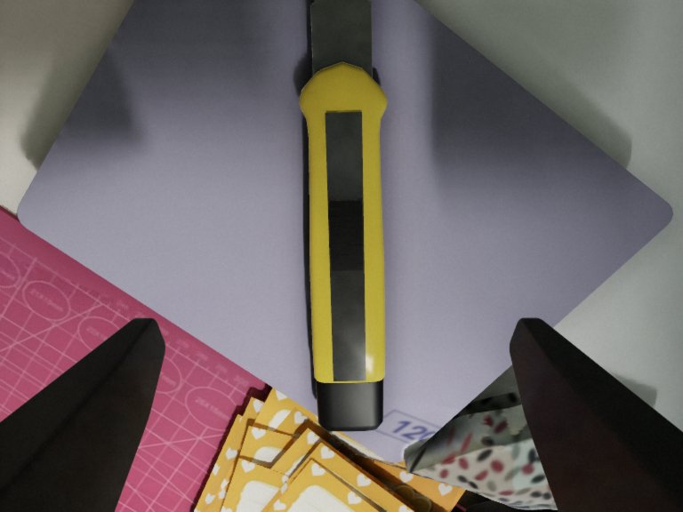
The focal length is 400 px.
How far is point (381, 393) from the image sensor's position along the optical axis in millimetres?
138

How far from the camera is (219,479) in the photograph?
0.598 ft

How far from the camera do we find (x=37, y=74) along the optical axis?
160 millimetres

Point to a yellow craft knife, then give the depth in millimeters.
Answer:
(351, 98), 120 millimeters

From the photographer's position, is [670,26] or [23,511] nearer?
[23,511]

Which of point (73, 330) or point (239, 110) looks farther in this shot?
point (73, 330)

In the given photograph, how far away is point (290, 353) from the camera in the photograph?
0.147m

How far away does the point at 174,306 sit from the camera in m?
0.145

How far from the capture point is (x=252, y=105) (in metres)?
0.132

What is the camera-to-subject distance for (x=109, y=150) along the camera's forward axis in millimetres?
135

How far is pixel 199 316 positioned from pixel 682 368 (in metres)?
0.208

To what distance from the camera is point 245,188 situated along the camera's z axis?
0.137 m

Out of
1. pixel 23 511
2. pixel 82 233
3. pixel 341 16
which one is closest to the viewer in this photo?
pixel 23 511

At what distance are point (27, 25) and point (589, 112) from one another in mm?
223

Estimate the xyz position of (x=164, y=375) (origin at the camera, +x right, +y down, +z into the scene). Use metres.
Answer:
(-0.078, 0.053, 0.179)

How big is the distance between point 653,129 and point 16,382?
291mm

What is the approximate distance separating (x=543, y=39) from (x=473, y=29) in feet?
0.090

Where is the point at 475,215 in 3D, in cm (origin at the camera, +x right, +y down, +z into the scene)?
(4.6, -1.4, 13.8)
